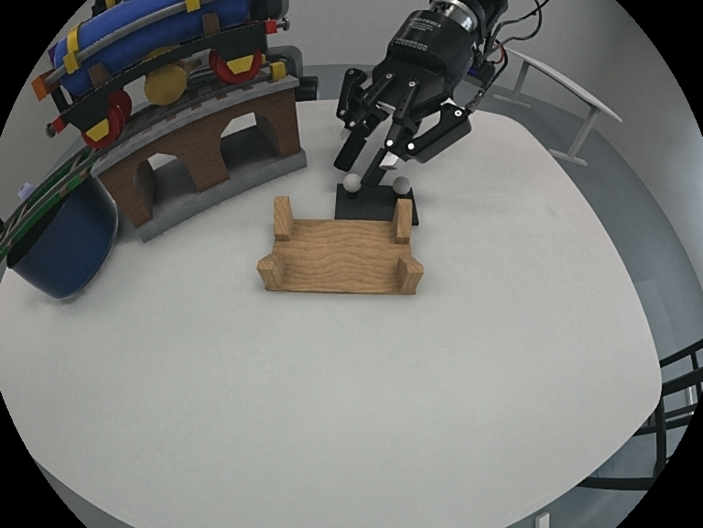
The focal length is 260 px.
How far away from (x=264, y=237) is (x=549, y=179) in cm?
42.1

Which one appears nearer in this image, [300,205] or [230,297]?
[230,297]

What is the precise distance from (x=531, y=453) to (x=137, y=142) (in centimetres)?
40.9

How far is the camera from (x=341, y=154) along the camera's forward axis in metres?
0.224

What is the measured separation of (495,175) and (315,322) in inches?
11.68

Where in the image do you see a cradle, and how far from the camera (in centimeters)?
(362, 231), 22.8 centimeters

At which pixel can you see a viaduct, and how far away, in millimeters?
(194,114), 164 millimeters

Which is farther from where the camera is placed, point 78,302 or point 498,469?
point 78,302

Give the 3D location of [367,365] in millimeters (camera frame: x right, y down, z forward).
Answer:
(11, 71, 172)

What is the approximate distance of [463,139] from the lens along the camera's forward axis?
1.122 ft

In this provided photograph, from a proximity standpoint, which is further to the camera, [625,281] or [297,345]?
[625,281]

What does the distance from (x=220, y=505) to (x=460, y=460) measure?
0.573 ft

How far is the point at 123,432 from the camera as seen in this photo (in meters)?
0.122

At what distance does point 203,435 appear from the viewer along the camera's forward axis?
136mm

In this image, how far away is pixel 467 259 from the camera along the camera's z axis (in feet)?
0.729

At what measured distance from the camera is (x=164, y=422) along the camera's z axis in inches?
5.33

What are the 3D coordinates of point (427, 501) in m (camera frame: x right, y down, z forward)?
(0.052, 0.162, 0.117)

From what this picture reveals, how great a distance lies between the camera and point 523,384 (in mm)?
160

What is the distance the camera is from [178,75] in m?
0.147
